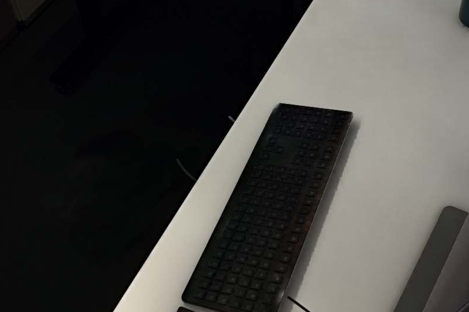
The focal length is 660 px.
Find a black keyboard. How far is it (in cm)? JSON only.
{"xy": [249, 247], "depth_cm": 107.0}
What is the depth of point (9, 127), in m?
2.561
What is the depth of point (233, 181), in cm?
119.2
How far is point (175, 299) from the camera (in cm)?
104.9
